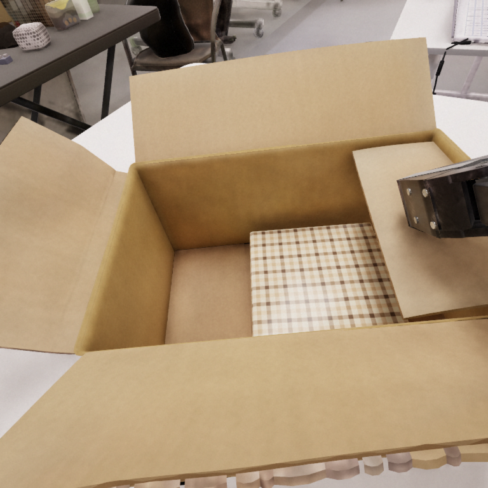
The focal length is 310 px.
**Where along the depth axis is the white dotted pack at <35, 37>, counting from the camera? Measure in centimeters.**
93.7

**Estimate the white dotted pack at <35, 37>'s real width, not how big it looks in the image. Measure in centimeters.**
9.6

